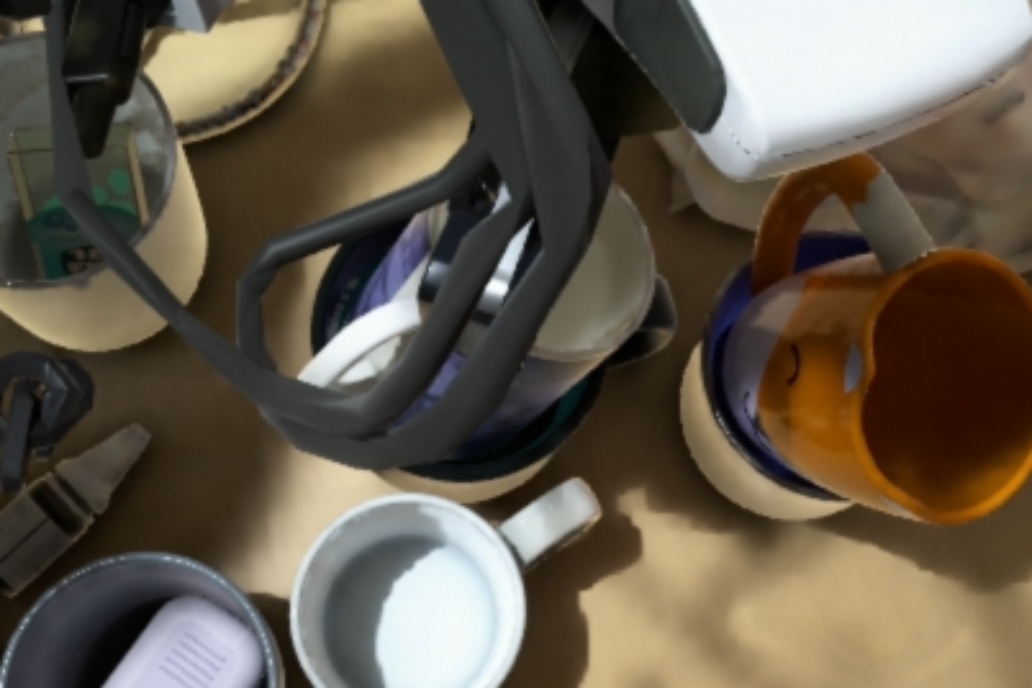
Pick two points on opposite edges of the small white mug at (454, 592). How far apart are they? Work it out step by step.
Actual size ≈ 7.3 cm
Opposite edges: (333, 521), (523, 632)
Size in the image = sqrt((523 - 333)^2 + (632 - 521)^2) = 220 px
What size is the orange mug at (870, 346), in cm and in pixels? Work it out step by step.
Actual size ≈ 11.5 cm
Opposite edges: (754, 254), (1029, 472)
Size in the image = sqrt((1029 - 754)^2 + (472 - 254)^2) = 351 px
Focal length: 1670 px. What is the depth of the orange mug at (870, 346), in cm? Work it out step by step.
Depth = focal length * actual size / size in the image = 1670 * 11.5 / 351 = 54.7 cm
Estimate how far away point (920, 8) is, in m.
0.290
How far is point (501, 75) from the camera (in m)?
0.139
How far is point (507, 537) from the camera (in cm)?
57.2
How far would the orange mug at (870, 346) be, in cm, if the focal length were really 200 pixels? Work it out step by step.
Depth = focal length * actual size / size in the image = 200 * 11.5 / 351 = 6.6 cm
